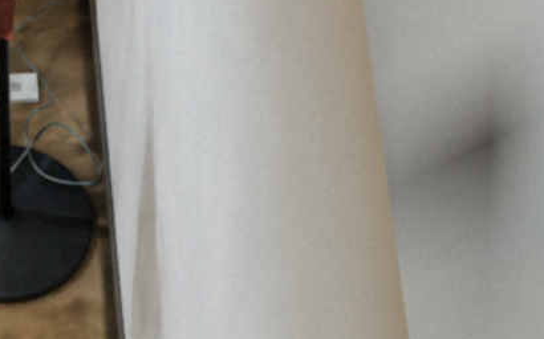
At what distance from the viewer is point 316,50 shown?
2.96m

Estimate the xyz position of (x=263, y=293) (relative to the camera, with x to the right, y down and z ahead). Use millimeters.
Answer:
(-8, 121, 3416)

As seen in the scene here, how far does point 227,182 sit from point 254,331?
242 mm

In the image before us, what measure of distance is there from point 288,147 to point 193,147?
2.915ft

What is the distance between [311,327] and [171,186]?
4.231ft

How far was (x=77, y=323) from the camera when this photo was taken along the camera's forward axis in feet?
17.44

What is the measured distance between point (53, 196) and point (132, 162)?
0.49 meters

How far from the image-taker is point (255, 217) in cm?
345.6

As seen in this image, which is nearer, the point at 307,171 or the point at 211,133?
the point at 307,171

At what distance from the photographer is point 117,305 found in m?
5.30

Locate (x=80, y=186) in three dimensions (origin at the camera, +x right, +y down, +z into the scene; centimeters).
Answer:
(-29.7, 2.6, 541.9)

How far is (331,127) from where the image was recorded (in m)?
2.89

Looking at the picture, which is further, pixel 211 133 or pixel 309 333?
pixel 211 133

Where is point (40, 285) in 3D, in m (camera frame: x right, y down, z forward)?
(-0.351, 0.176, 5.319)

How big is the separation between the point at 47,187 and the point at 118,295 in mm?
249

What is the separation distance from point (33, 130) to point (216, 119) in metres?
1.74

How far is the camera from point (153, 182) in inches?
181.39

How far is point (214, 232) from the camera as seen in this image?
385.6cm

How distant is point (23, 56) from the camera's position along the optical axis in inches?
218.70

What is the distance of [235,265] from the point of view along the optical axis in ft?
11.99
